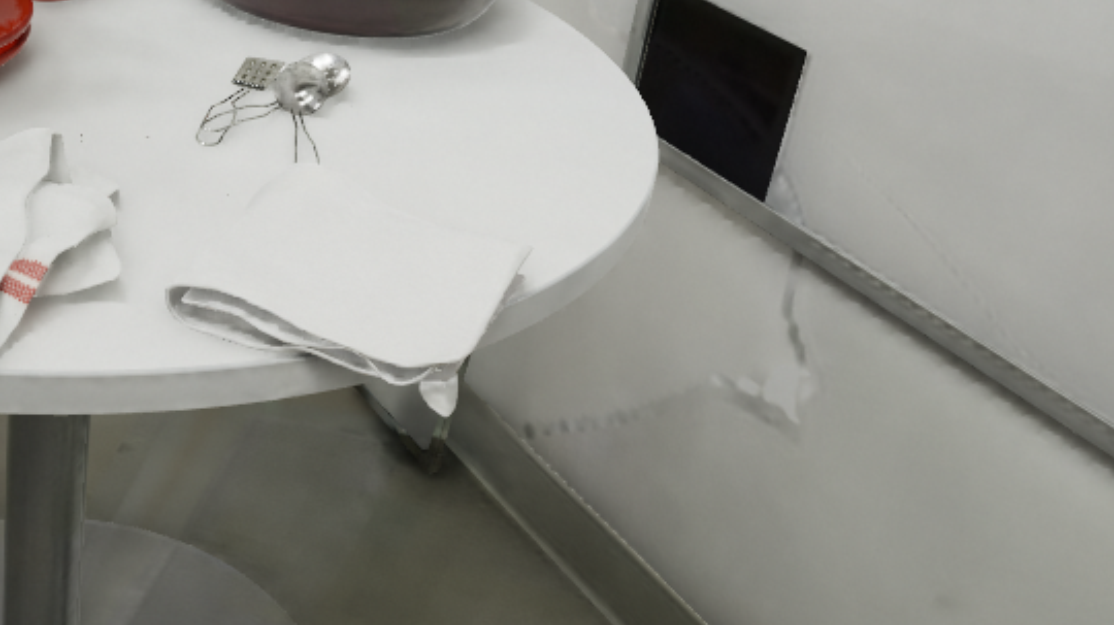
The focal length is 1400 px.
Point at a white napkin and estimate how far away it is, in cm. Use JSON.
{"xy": [322, 229], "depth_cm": 78.0}
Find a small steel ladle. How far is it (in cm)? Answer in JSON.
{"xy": [293, 93], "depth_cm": 100.2}
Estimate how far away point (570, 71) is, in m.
1.151
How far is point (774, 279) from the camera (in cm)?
137.3
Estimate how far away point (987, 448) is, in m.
1.185
